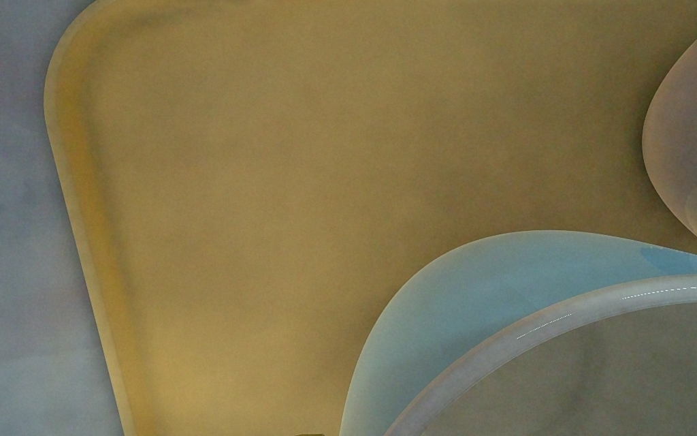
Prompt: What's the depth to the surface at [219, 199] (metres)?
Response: 0.191 m

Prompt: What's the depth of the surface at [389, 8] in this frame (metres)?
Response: 0.186 m

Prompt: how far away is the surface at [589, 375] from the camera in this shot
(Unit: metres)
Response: 0.163 m

